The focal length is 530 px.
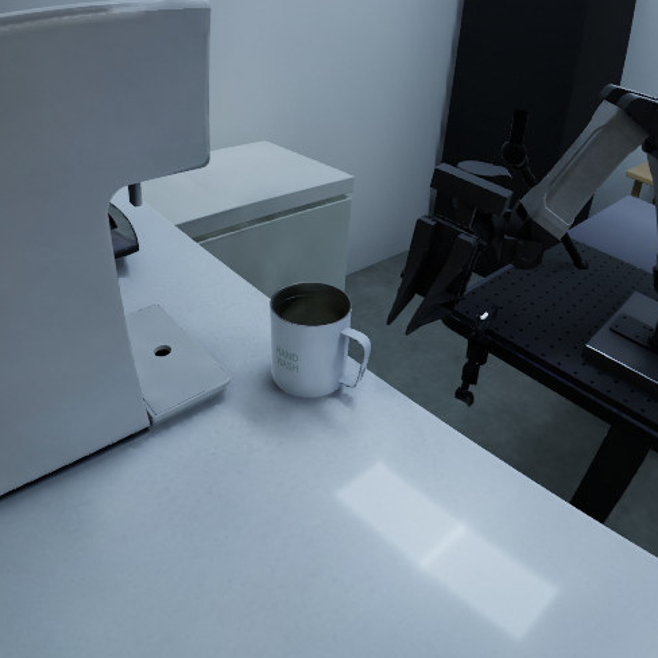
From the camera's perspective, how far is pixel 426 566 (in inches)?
15.71

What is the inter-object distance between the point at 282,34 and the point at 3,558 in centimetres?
171.6

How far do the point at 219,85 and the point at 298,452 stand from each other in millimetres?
1421

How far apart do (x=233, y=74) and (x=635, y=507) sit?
189.5cm

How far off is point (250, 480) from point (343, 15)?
1790 mm

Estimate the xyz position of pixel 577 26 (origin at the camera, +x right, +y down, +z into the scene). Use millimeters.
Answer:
(957, -1173, 1645)

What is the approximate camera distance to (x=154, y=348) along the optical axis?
0.576 m

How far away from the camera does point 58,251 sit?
0.349 m

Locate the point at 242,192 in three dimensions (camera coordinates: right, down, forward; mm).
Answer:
(-236, -360, 1358)

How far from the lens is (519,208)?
2.138 feet

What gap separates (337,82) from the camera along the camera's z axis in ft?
6.107

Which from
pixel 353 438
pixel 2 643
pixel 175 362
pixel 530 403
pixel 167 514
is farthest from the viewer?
pixel 530 403

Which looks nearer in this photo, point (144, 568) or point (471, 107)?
point (144, 568)

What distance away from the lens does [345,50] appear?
70.93 inches

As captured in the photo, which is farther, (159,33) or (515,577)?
(515,577)

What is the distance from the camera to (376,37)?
73.23 inches

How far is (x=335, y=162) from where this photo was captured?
206.7cm
